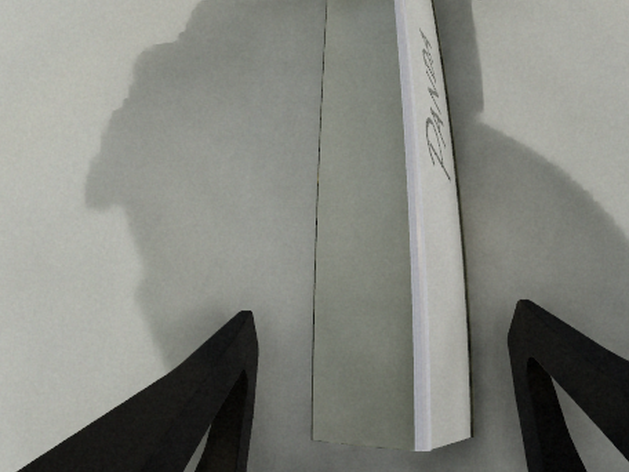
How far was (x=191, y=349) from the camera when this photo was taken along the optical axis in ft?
0.43

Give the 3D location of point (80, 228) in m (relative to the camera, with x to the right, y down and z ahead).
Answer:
(-0.082, -0.004, 0.150)

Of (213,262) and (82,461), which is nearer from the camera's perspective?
(82,461)

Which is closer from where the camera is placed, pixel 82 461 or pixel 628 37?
pixel 82 461

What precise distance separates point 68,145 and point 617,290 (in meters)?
0.20

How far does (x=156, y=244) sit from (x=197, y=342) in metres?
0.04

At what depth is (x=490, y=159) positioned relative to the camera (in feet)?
0.48

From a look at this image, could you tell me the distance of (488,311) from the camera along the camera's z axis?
12.7cm

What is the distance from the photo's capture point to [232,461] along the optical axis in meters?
0.09

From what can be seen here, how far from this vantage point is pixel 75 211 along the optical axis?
153 millimetres

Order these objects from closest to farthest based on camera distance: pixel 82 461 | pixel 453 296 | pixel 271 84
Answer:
pixel 82 461, pixel 453 296, pixel 271 84

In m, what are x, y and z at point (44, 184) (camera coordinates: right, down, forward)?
(-0.104, -0.021, 0.159)

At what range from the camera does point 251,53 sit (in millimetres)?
172

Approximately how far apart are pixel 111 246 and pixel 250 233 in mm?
49

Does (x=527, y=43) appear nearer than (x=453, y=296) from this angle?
No

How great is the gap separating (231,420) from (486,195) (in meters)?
0.10

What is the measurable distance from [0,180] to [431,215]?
0.555 feet

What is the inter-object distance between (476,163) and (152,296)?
112 mm

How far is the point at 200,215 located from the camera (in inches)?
5.78

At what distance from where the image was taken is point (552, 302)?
126mm

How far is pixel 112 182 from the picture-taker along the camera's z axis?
155mm

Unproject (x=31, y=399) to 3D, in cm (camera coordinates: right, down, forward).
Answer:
(-9.6, 5.2, 12.9)

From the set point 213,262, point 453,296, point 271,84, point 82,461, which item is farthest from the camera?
point 271,84
